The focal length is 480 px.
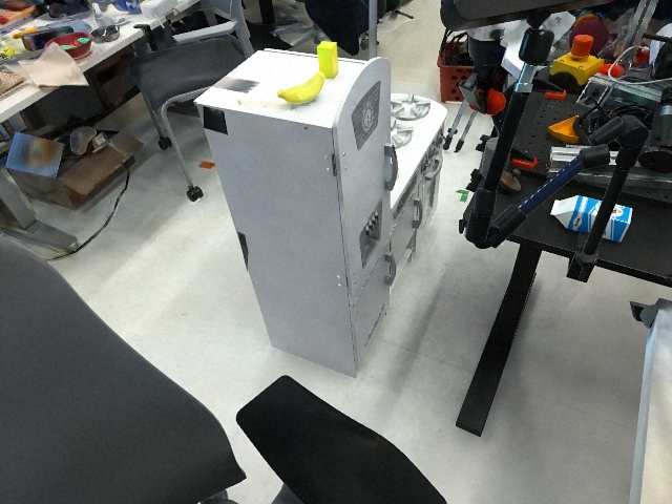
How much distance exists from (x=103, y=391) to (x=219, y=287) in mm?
1213

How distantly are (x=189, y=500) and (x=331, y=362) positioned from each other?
2.497 ft

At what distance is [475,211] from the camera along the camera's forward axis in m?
0.54

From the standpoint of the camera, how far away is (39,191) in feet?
6.78

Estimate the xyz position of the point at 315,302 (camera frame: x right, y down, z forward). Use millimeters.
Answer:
(-52, 129, 1207)

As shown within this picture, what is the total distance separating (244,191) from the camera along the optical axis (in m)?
1.03

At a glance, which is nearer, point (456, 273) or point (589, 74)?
point (589, 74)

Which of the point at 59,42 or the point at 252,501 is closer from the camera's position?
the point at 252,501

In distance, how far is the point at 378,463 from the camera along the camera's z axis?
479 millimetres

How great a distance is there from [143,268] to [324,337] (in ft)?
2.80

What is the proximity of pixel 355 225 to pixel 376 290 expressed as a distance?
0.35 meters

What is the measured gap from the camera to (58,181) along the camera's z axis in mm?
1935

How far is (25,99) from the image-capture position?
152.0 centimetres

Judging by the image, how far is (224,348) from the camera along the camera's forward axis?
1504 mm

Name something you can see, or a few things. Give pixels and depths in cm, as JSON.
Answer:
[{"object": "black orange clamp", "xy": [517, 155], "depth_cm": 85.1}, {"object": "toy fridge", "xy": [355, 139], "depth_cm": 88.6}, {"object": "toy banana", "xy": [294, 92], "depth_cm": 84.8}, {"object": "grey burner grate", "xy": [401, 112], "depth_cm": 153.5}]

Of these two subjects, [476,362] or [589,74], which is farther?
[476,362]

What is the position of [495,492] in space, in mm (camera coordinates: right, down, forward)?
(383, 580, 1151)

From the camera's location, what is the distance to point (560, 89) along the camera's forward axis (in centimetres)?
99.8
